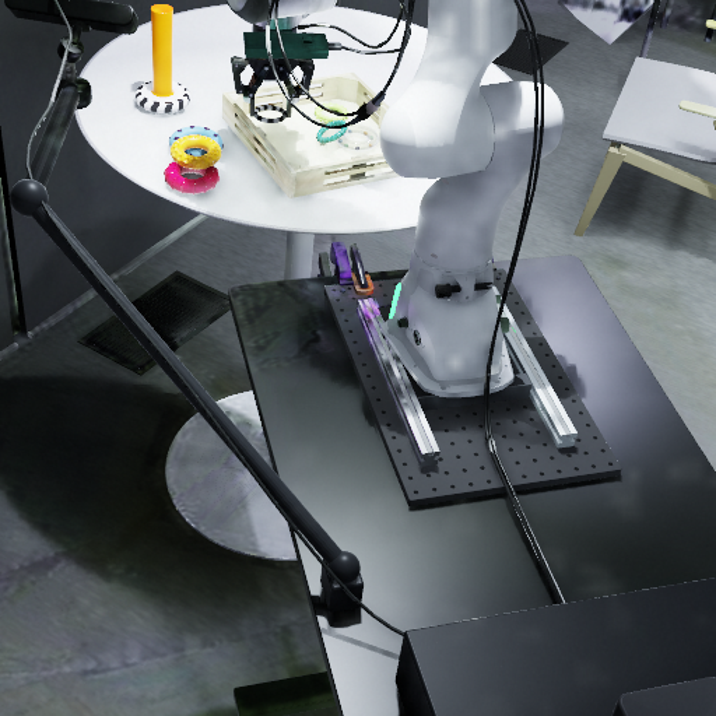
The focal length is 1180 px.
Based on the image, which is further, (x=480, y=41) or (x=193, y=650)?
(x=193, y=650)

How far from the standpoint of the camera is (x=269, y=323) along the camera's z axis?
70.20 inches

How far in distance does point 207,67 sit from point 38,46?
712mm

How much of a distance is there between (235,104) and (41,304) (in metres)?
1.361

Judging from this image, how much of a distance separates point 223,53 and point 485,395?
45.75 inches

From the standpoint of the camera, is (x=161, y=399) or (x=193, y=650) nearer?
(x=193, y=650)

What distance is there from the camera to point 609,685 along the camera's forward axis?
1.236 meters

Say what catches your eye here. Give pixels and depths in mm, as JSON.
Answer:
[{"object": "orange post", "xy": [162, 38], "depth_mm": 2148}, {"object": "red ring", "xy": [190, 186], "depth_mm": 2009}, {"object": "yellow ring", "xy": [176, 155], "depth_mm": 2036}]

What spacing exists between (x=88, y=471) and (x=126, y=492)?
0.397 feet

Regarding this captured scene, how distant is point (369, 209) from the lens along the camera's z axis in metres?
2.048

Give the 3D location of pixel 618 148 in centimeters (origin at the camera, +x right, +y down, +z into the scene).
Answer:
(81.9, -65.6, 369.4)

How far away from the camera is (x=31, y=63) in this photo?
113.62 inches

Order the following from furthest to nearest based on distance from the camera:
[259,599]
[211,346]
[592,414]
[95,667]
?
1. [211,346]
2. [259,599]
3. [95,667]
4. [592,414]

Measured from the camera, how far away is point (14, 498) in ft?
9.410

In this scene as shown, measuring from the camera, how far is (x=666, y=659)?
1268 millimetres

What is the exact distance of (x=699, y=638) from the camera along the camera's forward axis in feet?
4.244

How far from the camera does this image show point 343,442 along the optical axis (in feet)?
5.270

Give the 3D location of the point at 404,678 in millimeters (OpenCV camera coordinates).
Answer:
(51, 350, 1283)
